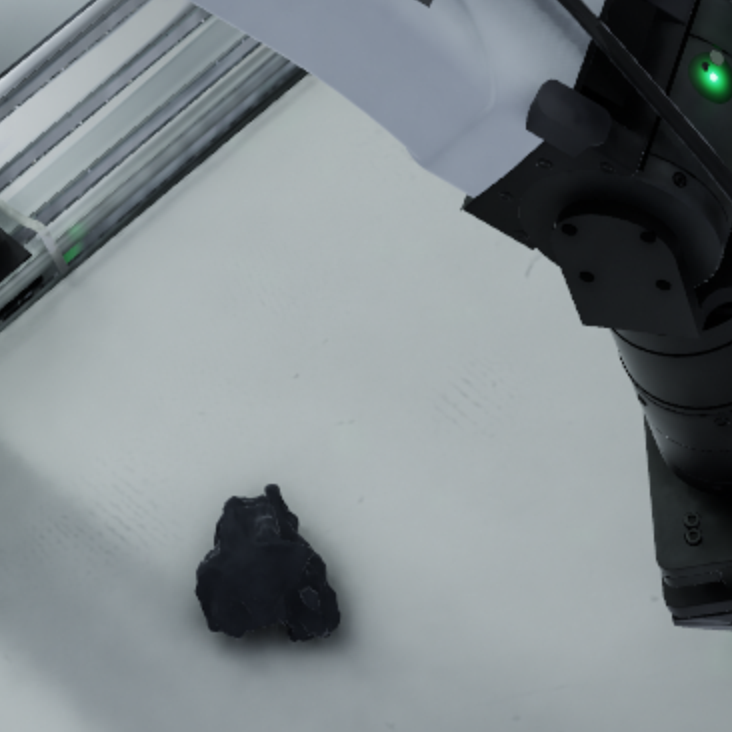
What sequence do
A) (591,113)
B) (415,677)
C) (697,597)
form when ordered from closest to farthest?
(591,113) < (697,597) < (415,677)

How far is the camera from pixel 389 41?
23.24 inches

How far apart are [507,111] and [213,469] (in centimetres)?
36.3

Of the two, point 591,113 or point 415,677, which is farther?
point 415,677

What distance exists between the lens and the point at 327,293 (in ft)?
3.15

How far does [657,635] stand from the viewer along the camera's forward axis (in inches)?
33.63

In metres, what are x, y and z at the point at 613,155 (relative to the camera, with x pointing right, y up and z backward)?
(0.064, 0.055, -0.591)

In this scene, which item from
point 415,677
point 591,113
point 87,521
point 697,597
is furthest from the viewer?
point 87,521

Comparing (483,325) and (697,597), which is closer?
(697,597)

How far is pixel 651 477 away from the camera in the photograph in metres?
0.76

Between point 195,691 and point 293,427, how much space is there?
4.70 inches

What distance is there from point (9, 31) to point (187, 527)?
0.889 ft

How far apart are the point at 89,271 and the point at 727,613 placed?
1.159 ft

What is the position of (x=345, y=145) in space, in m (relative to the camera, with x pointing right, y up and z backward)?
(-0.009, 0.096, -0.999)

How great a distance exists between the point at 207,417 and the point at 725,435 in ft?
0.95

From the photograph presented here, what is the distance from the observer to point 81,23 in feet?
3.42

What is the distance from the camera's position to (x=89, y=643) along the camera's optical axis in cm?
88.8

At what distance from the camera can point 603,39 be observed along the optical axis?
58.6 cm

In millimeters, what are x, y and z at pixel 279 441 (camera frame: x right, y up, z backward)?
(-35, -30, -924)

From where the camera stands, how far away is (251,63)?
1.01 m

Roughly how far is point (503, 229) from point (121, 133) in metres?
0.40

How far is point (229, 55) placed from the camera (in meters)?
1.03
